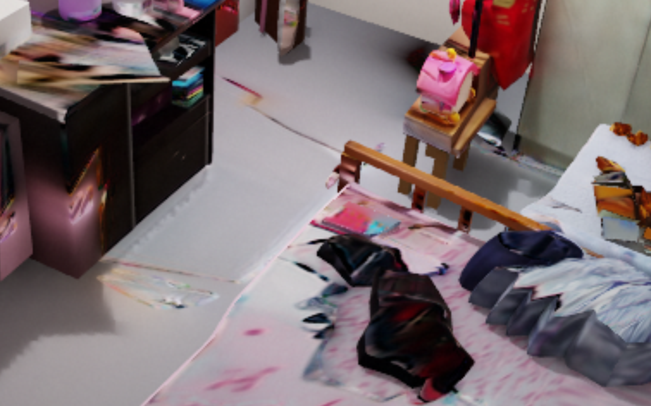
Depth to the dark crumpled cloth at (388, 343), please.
It's roughly 2.64 m from the lens.
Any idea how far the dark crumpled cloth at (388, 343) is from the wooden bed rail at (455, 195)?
Looks like 0.56 m.
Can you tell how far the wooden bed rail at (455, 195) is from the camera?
The depth is 3.02 m.
